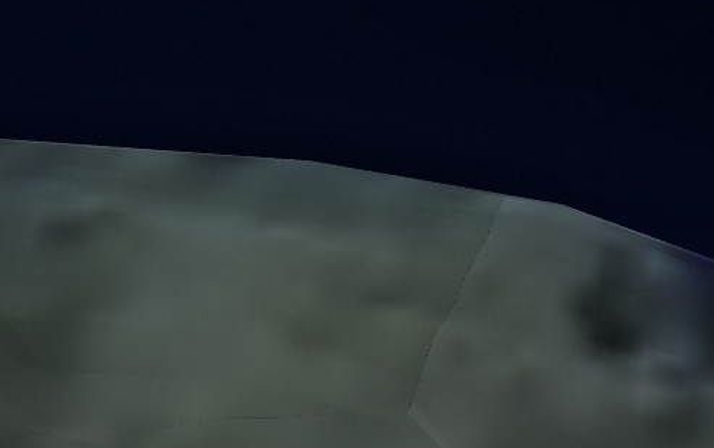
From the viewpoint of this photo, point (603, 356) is 0.38 meters away.
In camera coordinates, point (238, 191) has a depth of 0.41 meters.
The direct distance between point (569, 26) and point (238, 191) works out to 0.05 meters.
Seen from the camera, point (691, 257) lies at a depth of 0.40 meters.
